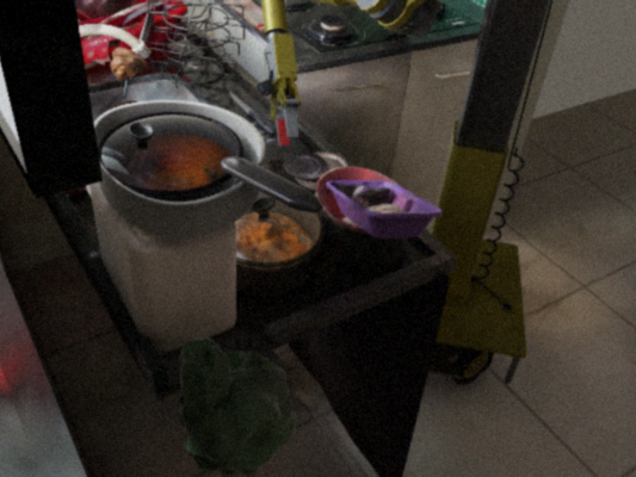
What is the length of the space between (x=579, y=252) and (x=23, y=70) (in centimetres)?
245.0

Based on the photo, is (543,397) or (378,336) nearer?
(378,336)

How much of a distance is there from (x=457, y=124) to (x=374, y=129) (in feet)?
1.306

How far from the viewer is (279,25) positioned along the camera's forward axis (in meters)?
1.374

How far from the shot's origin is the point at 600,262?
2667 mm

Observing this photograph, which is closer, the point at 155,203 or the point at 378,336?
the point at 155,203

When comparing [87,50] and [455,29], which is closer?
[87,50]

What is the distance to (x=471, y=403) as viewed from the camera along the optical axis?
208.7cm

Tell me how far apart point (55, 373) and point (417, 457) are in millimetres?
1111

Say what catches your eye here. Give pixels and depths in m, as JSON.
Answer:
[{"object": "grey round container", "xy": [166, 227], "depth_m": 0.845}]

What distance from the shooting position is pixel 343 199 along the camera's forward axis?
1.119 m

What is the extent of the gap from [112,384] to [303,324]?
3.944 feet

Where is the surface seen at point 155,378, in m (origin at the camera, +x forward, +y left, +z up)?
(0.924, 0.221, -0.191)

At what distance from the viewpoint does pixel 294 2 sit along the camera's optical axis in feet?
6.937

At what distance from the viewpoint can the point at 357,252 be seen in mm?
1140

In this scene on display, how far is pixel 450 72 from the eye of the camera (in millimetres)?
2165

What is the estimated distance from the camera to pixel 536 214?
289.0 centimetres

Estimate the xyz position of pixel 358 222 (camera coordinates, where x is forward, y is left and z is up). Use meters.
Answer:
(1.091, -0.066, 0.026)
